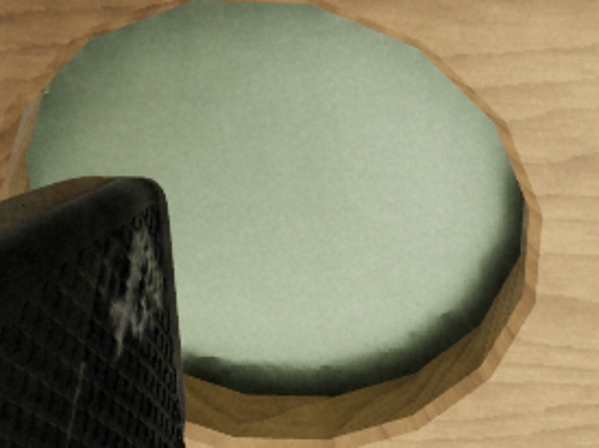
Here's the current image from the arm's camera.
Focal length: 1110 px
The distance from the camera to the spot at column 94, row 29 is 12.7 cm.
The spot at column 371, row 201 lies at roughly 15.1 cm from the camera.
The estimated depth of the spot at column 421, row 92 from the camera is 14.1 cm.
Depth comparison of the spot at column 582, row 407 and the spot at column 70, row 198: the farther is the spot at column 582, row 407.
